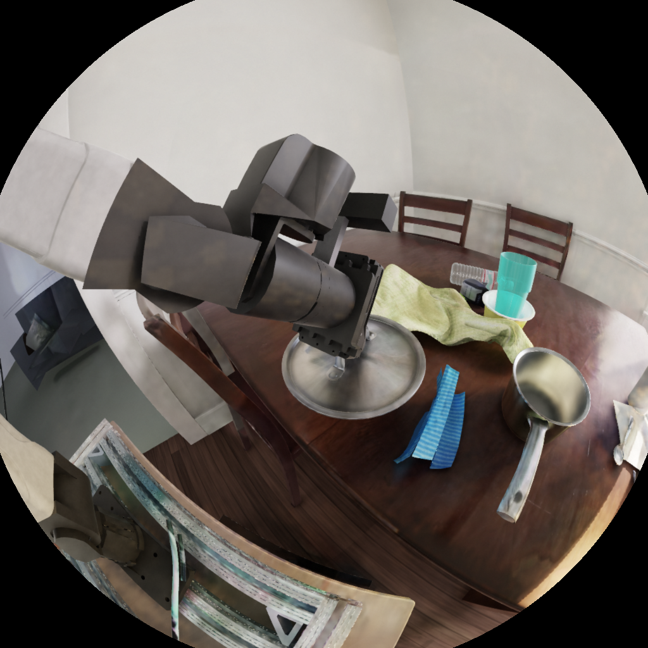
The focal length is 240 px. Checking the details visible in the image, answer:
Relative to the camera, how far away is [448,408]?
0.269 meters

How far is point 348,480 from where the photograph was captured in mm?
262

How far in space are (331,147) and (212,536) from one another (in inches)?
53.05

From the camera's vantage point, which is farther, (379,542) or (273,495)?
(273,495)

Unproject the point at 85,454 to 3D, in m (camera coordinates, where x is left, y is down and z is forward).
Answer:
(0.424, 0.232, 0.228)

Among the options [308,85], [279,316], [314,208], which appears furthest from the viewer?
[308,85]

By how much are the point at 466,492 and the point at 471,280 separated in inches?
20.23

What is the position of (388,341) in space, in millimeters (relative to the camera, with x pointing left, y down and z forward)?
(-91, 24, 328)

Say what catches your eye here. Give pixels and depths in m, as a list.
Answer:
- silver pot (559,386): 0.261 m
- blue towel (438,427): 0.249 m
- teal cup (521,284): 0.363 m
- chair (527,217): 0.904 m

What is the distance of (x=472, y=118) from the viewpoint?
2.805ft

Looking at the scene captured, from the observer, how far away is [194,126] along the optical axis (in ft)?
1.834

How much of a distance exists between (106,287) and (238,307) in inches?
3.22

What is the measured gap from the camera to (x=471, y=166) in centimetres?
105.8

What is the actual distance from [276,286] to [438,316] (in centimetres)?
42.4

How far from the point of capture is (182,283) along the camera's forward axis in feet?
0.292

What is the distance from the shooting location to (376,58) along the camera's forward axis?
78.4 centimetres

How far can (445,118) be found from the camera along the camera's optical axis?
0.977 meters

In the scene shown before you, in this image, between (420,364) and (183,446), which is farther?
(183,446)
